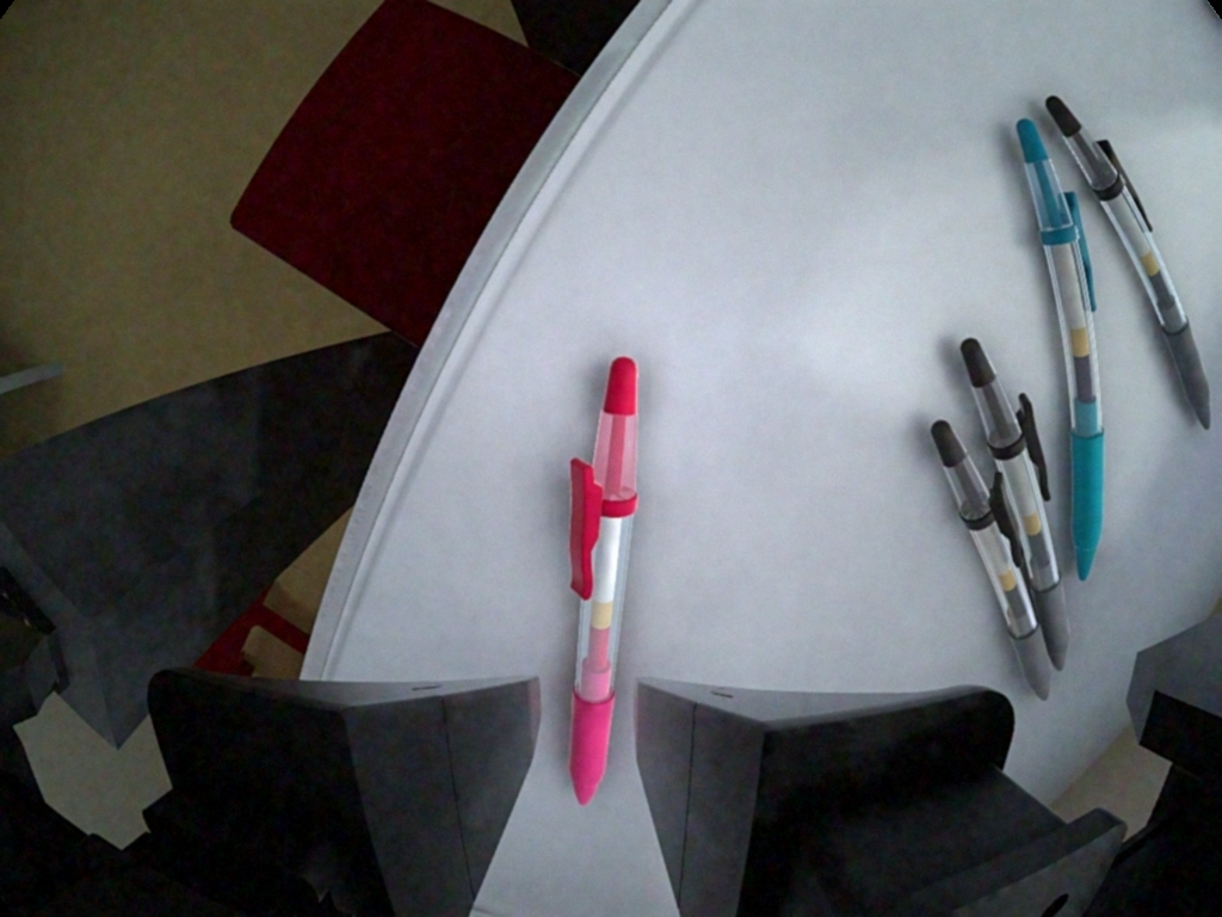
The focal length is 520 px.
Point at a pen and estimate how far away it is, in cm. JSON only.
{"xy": [599, 498], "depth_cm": 10.9}
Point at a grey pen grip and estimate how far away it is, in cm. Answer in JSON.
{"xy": [1189, 379], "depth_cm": 9.8}
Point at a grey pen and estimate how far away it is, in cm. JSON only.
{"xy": [1154, 278], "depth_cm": 8.9}
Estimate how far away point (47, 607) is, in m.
0.151
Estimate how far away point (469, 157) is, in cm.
39.4
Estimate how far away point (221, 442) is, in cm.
32.2
